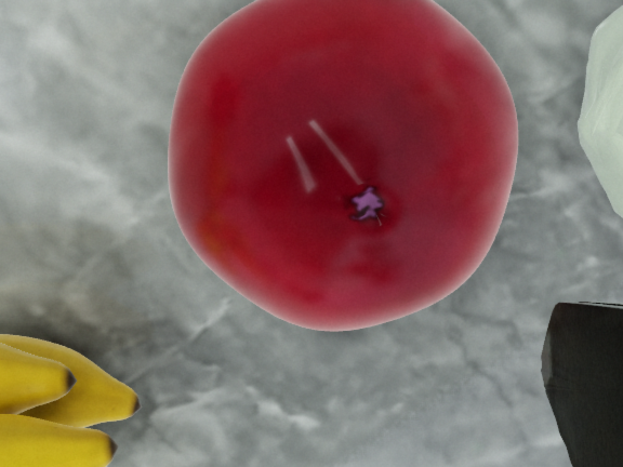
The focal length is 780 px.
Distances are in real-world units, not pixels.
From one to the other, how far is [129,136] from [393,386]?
102 mm

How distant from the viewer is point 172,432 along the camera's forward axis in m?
0.222

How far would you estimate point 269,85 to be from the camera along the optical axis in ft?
0.439

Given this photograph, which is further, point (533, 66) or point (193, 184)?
point (533, 66)

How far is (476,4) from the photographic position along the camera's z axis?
194 millimetres

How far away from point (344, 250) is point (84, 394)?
85 mm

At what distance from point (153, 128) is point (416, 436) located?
0.117 metres

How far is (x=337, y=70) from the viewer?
0.133 meters

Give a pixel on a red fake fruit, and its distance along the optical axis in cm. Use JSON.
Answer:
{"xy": [379, 167], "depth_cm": 13.2}

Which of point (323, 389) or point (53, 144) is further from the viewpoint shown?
point (323, 389)

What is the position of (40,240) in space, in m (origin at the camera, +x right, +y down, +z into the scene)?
(-0.070, 0.002, 0.201)

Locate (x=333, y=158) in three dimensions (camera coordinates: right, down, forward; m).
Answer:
(0.004, -0.013, 0.131)

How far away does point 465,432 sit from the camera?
0.233 meters

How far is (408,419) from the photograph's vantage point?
229 millimetres

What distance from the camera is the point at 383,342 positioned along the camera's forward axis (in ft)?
0.723

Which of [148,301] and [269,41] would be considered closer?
[269,41]

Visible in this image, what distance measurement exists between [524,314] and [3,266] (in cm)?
14.2

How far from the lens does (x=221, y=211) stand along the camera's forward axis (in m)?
0.141
